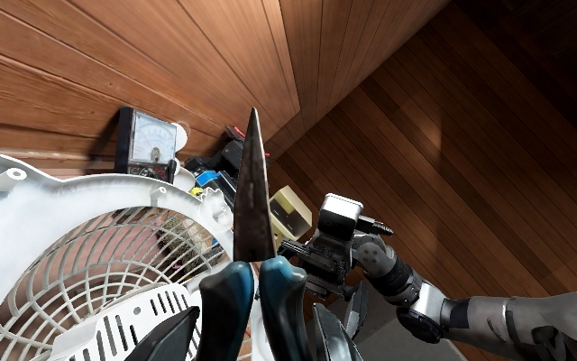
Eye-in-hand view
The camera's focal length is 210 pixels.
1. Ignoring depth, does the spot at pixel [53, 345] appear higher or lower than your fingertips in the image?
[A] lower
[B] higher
[A]
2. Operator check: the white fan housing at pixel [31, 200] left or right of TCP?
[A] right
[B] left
[B]
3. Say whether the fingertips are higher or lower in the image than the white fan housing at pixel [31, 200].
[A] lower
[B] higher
[A]
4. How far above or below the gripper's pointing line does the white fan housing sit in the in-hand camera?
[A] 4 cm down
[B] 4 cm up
[B]
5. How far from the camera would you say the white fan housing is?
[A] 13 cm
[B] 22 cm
[A]
